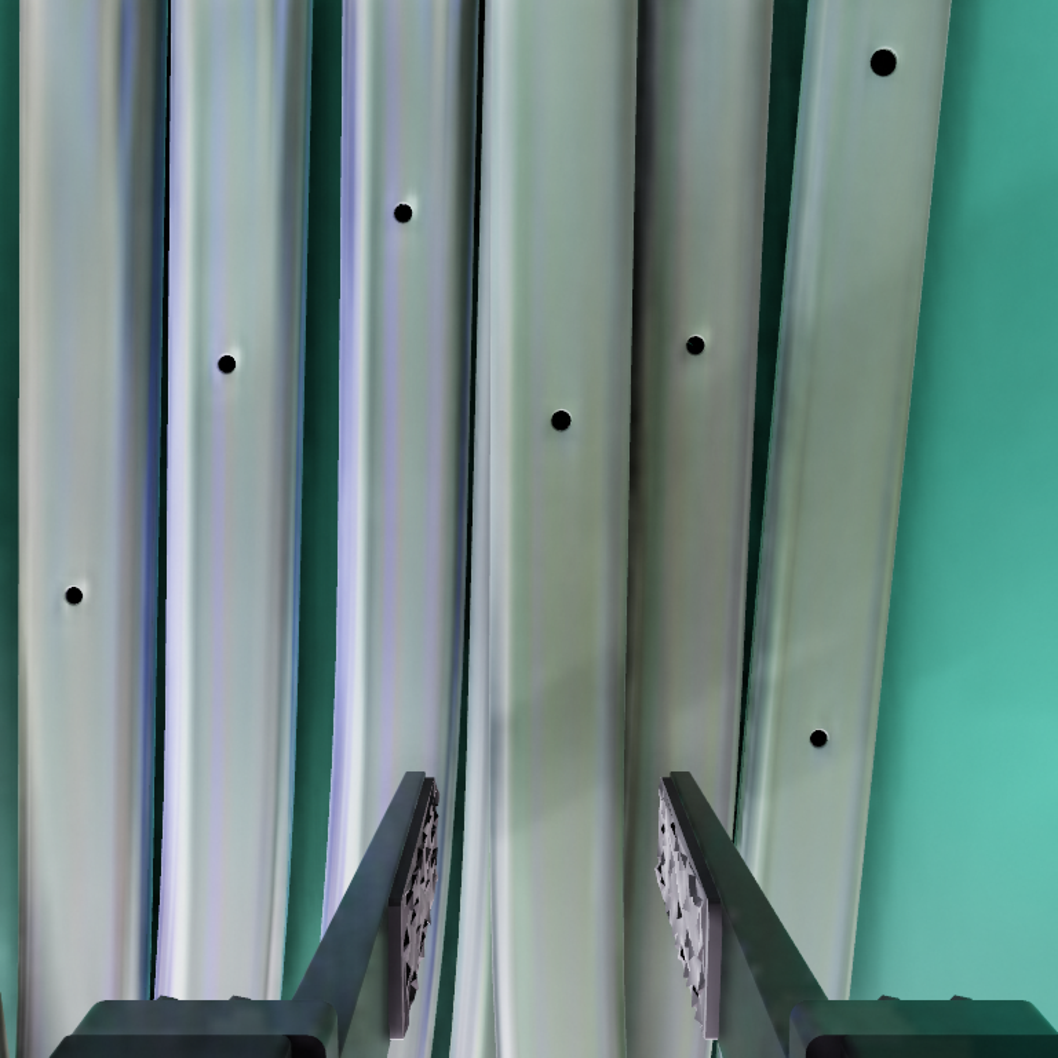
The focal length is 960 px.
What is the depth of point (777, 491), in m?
0.208
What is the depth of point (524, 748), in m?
0.195
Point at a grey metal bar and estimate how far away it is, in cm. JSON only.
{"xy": [818, 630], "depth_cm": 20.8}
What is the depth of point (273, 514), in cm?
20.7
